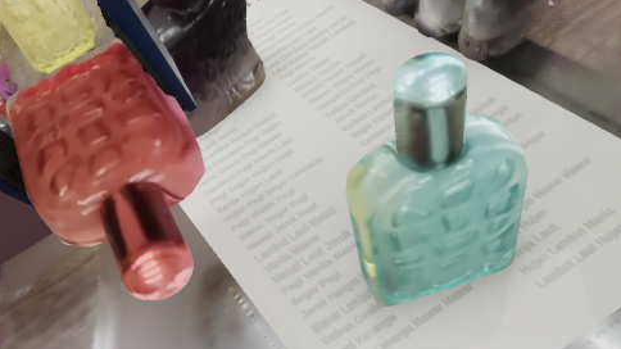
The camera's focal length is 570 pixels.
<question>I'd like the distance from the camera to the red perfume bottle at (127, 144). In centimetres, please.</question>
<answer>17.8</answer>
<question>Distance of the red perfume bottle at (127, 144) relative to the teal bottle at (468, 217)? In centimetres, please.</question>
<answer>12.7</answer>
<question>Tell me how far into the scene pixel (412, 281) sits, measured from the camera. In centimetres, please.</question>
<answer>24.8</answer>
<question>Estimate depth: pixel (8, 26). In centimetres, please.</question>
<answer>41.0</answer>
